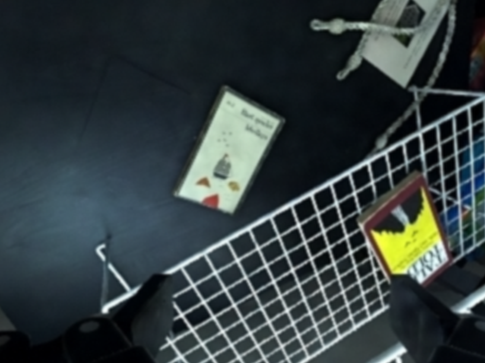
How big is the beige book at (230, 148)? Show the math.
Physical span ≈ 17.5 cm
Edges: (203, 203), (254, 102)
Apparent span = √((254 - 203)² + (203 - 102)²) = 113 px
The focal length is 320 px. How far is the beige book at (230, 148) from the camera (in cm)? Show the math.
Distance = focal length · physical span / apparent span = 320 · 17.5 / 113 = 49.6 cm
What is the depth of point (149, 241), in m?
0.511
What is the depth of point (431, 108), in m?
0.646
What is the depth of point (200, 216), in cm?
53.1
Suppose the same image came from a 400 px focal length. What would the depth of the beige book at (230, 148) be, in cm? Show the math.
Distance = focal length · physical span / apparent span = 400 · 17.5 / 113 = 61.9 cm
